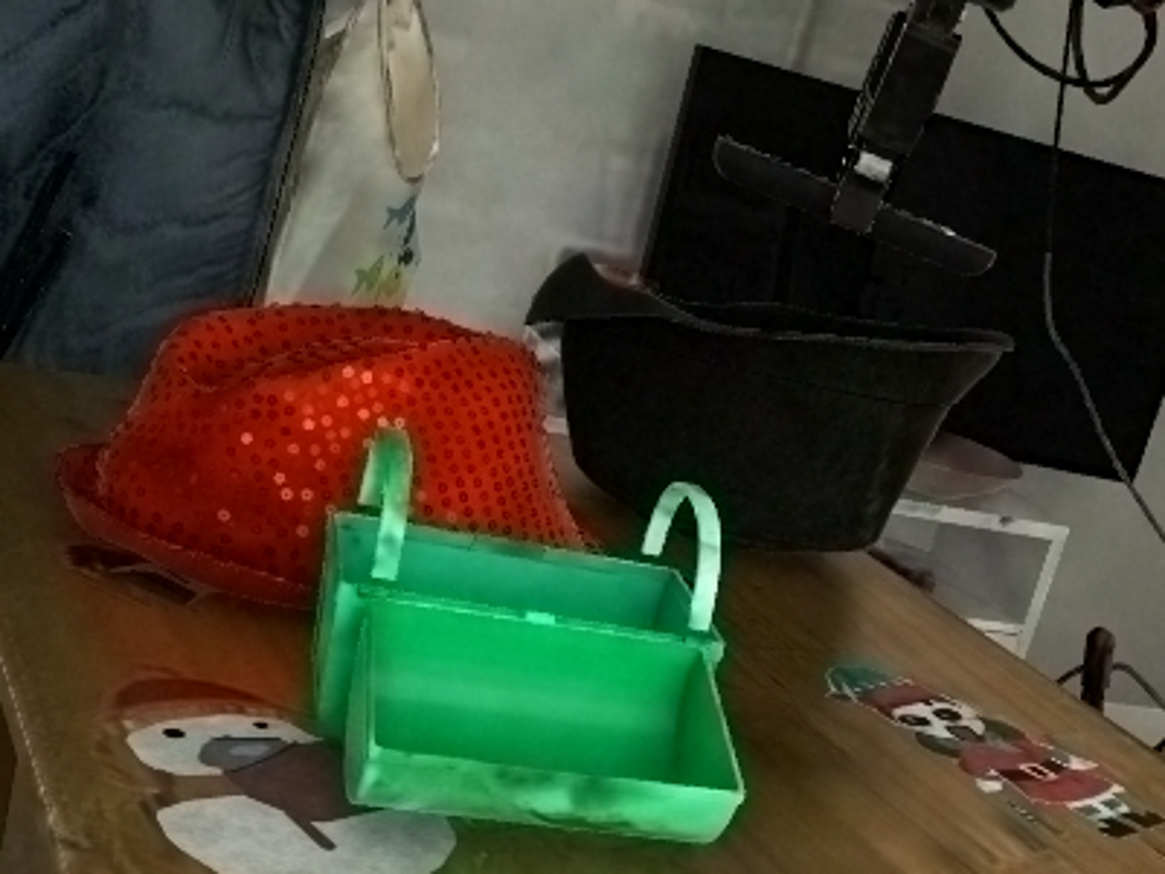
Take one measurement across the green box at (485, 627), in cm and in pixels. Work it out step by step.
Actual size ≈ 14.4 cm
Opposite edges: (316, 608), (723, 654)
Size in the image = √((723 − 316)² + (654 − 608)²) = 410 px
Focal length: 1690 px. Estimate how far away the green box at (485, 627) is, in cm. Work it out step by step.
Distance from the camera = focal length × actual size / size in the image = 1690 × 14.4 / 410 = 59.4 cm
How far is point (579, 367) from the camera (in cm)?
94.9
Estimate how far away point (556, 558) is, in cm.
65.3
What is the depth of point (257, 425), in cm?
68.2
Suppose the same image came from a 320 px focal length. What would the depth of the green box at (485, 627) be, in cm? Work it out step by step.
Distance from the camera = focal length × actual size / size in the image = 320 × 14.4 / 410 = 11.2 cm
